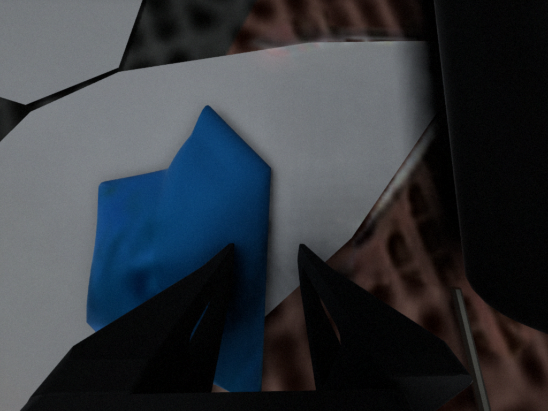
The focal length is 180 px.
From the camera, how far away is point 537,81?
0.074 m

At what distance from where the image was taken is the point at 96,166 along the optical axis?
0.137m

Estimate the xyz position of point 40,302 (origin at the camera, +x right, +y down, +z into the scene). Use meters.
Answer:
(-0.167, 0.069, 0.126)

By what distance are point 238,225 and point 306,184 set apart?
67 mm

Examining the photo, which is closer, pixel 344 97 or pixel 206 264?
pixel 206 264

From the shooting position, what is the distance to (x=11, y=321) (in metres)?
0.124

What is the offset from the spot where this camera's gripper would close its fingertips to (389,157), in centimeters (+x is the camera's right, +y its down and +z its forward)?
(10.3, -7.1, 3.7)

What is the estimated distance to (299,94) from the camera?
0.152 metres

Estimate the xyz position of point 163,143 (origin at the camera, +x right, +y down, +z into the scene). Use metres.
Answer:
(-0.089, -0.050, 0.142)

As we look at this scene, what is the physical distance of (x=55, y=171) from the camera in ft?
0.444

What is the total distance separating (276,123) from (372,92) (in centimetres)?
9.1

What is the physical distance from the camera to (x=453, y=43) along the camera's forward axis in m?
0.106

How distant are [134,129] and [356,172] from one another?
18.5 cm

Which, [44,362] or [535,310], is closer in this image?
[535,310]

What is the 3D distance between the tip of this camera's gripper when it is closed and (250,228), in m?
0.018

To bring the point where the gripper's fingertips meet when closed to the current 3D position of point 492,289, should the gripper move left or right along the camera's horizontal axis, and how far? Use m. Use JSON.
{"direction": "right", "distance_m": 0.115}

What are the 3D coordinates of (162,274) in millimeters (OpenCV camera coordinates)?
(-60, 38, 96)

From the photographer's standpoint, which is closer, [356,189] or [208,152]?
[208,152]

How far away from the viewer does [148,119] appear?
0.143 metres

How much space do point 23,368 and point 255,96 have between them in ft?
0.855

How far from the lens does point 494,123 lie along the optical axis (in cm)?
8.7

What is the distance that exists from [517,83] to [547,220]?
0.201 ft

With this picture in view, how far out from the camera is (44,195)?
0.437 feet

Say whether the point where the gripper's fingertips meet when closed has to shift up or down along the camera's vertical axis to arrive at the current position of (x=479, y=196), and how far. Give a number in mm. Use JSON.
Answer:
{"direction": "up", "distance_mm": 34}

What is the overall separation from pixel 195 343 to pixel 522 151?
0.168 metres
